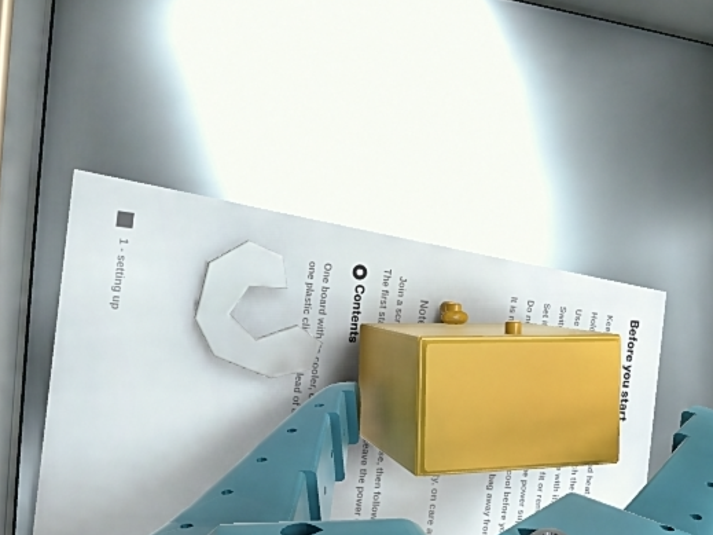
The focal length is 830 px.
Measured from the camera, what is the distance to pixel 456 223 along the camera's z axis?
7.23 inches

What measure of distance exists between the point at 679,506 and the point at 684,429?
0.025 meters

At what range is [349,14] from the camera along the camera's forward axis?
176mm

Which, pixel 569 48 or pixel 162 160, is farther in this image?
pixel 569 48

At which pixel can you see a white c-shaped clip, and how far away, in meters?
[241, 267], 0.168 meters

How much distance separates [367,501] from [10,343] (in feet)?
0.256

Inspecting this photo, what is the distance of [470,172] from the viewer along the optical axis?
7.25 inches

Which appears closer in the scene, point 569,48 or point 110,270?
point 110,270

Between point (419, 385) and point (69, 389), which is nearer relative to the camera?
point (419, 385)

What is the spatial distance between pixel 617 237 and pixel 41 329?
0.416 feet

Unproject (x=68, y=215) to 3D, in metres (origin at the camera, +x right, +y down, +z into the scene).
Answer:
(-0.055, -0.010, 0.164)

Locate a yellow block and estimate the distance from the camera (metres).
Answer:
(554, 418), 0.145 metres

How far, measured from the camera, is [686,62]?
197mm

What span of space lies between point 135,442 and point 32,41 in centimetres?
7.5

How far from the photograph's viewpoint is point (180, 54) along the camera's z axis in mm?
168

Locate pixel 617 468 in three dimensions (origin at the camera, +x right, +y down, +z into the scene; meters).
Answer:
(0.062, 0.048, 0.194)

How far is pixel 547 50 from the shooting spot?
0.188 meters

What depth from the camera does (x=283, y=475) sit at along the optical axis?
0.413 ft

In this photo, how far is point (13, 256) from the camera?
0.466ft
